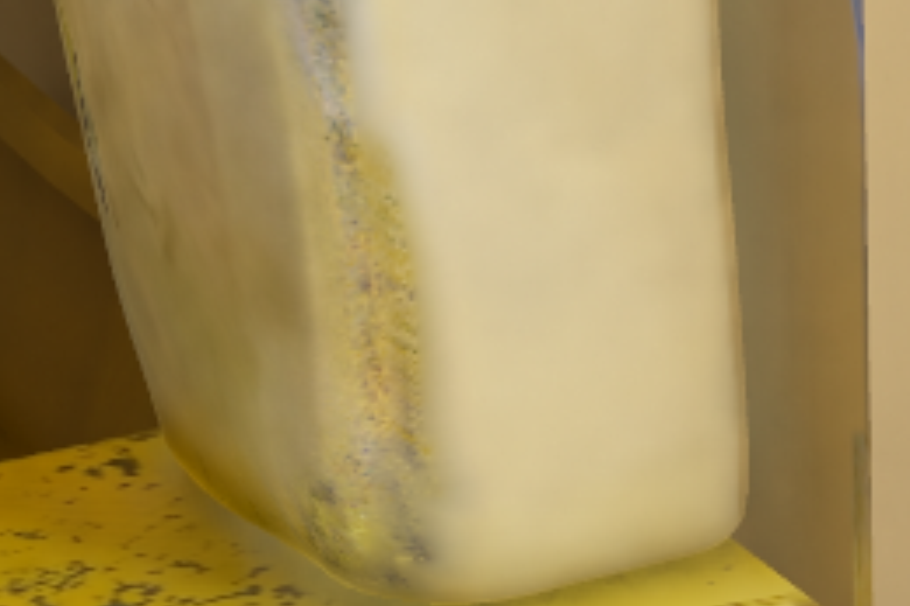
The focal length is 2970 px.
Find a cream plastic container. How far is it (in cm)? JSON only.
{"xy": [372, 218], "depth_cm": 81.7}
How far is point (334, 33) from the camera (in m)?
0.794
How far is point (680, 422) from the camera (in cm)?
88.6
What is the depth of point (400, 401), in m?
0.840
